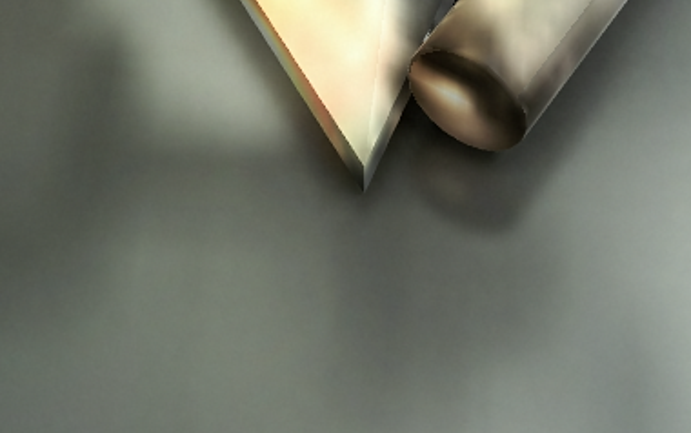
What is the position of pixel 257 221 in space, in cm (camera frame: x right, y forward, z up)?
(-1.5, 35.0, -0.1)

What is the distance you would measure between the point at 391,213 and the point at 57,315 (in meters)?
0.060

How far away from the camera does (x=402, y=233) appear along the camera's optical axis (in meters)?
0.348

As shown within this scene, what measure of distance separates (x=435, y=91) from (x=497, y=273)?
0.112ft

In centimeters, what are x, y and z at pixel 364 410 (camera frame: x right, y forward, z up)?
(0.3, 32.8, -3.2)

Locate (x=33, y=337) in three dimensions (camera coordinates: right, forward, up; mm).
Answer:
(-52, 337, -20)

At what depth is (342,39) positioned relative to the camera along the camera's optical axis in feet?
1.181

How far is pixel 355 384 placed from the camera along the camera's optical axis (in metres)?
0.331

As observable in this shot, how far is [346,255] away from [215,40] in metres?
0.054

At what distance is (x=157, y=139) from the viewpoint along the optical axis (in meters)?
0.361

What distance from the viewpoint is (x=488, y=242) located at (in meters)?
0.347

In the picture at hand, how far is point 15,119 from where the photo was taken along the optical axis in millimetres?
364

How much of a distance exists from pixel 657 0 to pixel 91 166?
0.363ft

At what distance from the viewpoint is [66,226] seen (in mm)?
350

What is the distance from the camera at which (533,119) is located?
0.346 metres

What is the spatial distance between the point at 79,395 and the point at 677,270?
0.339 feet

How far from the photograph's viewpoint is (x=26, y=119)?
36.4 centimetres

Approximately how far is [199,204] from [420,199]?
0.039m
